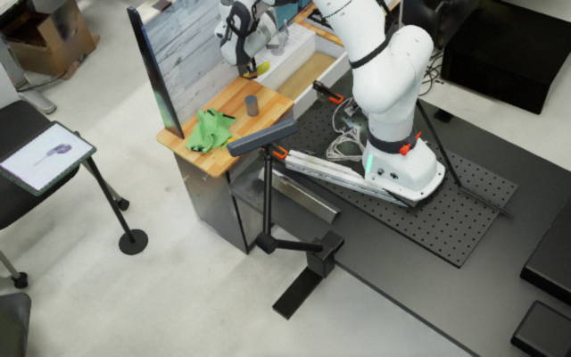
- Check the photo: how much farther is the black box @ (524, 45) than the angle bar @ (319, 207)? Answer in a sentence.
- Depth difference is 1.06 metres.
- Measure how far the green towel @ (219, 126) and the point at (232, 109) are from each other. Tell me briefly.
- Best guess: 0.12 metres.
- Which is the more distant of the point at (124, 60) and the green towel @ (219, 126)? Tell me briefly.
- The point at (124, 60).
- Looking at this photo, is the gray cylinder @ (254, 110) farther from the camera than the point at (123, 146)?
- No.
